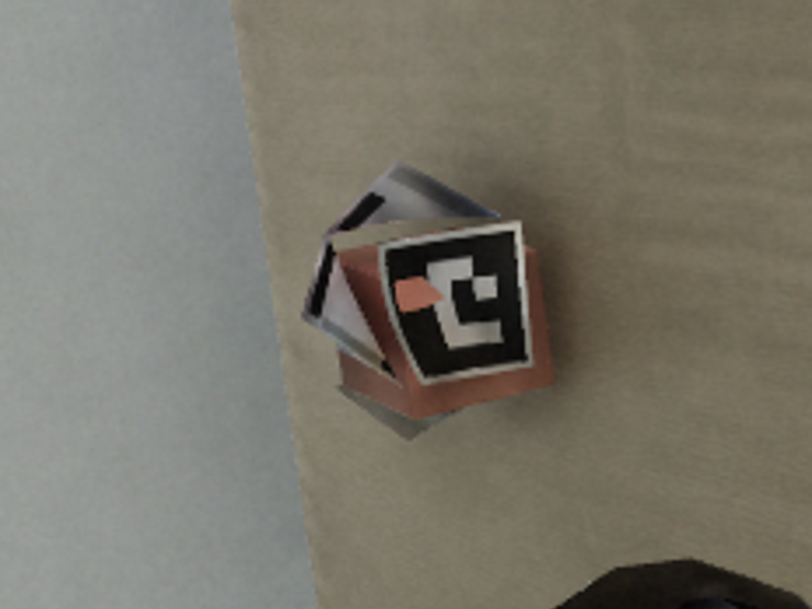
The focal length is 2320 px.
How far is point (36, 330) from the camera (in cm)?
57.1
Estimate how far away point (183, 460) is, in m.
0.597
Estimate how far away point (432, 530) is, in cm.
48.0
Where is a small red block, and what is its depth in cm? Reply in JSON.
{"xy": [411, 299], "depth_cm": 40.5}
